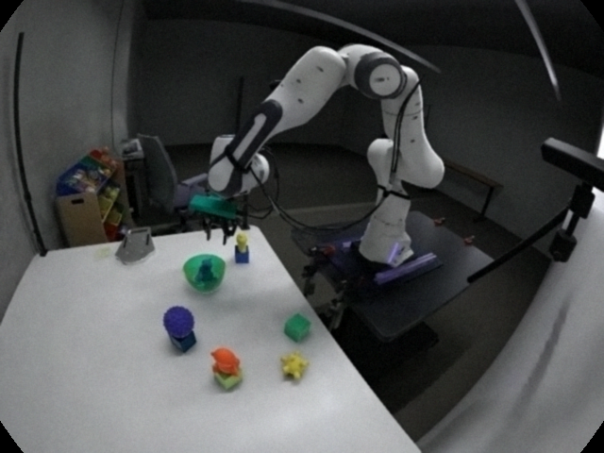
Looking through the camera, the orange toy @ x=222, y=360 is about 46.0 cm away.
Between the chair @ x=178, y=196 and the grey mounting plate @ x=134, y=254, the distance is 109.3 cm.
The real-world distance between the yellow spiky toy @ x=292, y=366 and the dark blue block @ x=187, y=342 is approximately 28.9 cm.
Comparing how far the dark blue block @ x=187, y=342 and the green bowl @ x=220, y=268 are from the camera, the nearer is the dark blue block.
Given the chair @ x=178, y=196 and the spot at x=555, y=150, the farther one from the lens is the chair @ x=178, y=196.
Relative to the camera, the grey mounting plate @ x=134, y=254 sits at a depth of 85.8 cm.
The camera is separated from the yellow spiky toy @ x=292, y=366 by 54.6 cm.
